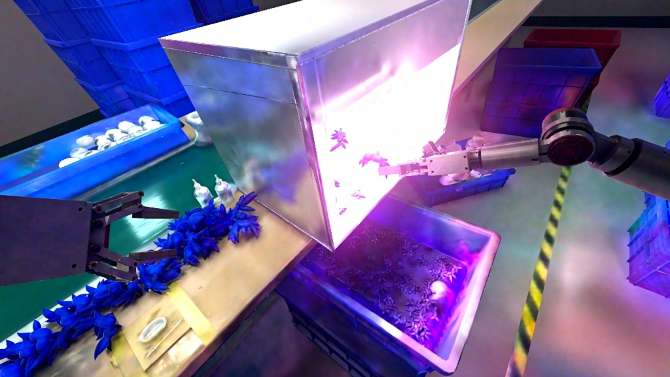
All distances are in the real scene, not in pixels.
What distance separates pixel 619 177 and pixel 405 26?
446 millimetres

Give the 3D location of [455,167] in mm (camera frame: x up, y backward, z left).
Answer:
(43, -518, -243)

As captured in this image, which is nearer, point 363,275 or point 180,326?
point 180,326

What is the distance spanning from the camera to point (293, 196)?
0.522 meters

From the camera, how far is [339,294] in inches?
27.65

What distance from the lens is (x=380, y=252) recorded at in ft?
2.862

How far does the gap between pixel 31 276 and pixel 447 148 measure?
1.932 m

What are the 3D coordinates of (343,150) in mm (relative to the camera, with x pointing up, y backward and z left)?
(125, -833, -29)

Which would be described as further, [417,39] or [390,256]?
[390,256]

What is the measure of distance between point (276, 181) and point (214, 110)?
0.673 feet

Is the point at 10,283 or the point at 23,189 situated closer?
the point at 10,283

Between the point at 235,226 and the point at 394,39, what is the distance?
0.514m

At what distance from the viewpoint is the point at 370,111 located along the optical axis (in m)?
0.970

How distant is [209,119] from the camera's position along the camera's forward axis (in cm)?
59.8

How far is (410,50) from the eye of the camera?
48.7cm

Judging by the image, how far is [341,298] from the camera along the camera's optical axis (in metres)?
0.694

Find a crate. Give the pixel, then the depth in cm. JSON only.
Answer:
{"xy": [464, 241], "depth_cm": 84.6}

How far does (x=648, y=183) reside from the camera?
0.416 meters
